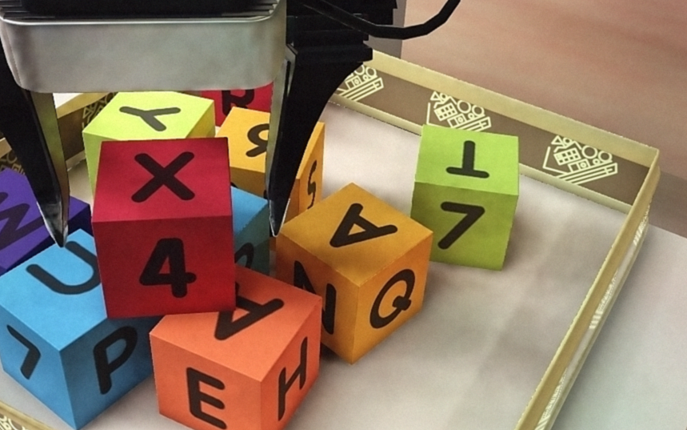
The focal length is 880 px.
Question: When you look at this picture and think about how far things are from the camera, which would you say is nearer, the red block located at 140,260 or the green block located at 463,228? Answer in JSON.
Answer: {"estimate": "red block"}

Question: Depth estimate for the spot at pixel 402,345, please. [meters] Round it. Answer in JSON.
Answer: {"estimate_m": 0.41}

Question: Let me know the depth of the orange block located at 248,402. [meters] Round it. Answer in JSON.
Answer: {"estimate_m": 0.34}

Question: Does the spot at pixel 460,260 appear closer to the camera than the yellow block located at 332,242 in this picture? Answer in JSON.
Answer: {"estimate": false}

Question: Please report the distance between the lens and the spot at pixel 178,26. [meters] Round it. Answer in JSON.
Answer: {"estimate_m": 0.23}

